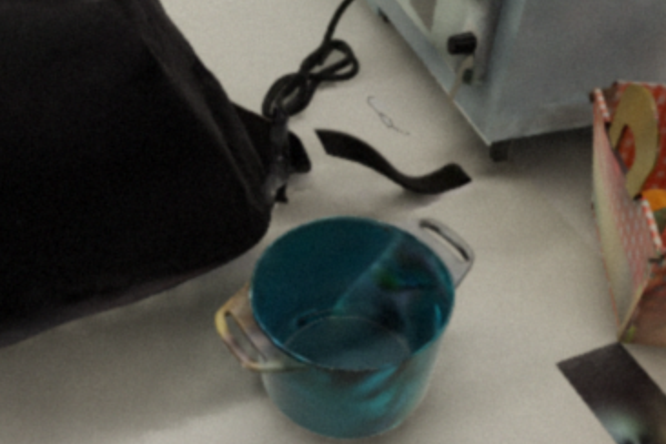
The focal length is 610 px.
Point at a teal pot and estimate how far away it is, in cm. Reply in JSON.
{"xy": [326, 312], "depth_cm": 42.4}
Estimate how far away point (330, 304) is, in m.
0.42
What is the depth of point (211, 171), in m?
0.33
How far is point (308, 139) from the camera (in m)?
0.57
